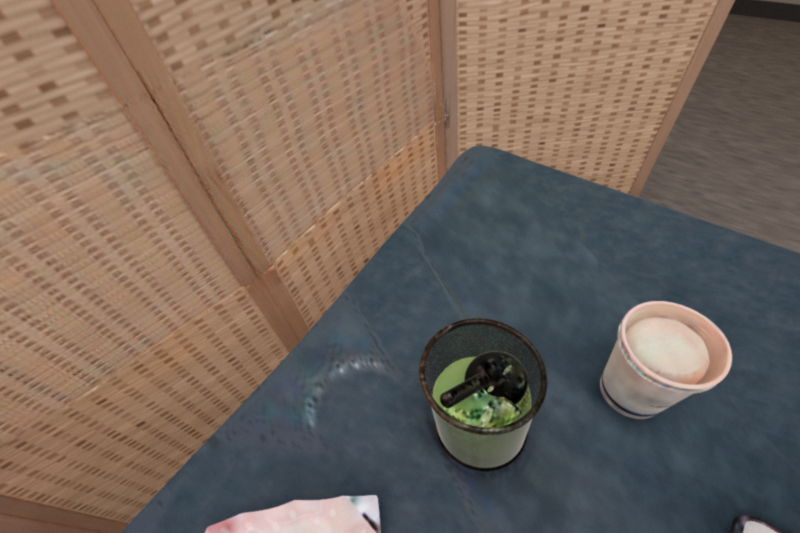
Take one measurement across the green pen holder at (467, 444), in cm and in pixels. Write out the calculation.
Real span ≈ 13.0 cm
Edge pixels: (465, 319), (511, 463)
Apparent span = √((511 - 465)² + (463 - 319)²) = 151 px
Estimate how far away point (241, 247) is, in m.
0.570
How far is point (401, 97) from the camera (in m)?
0.705
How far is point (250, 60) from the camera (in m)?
0.466
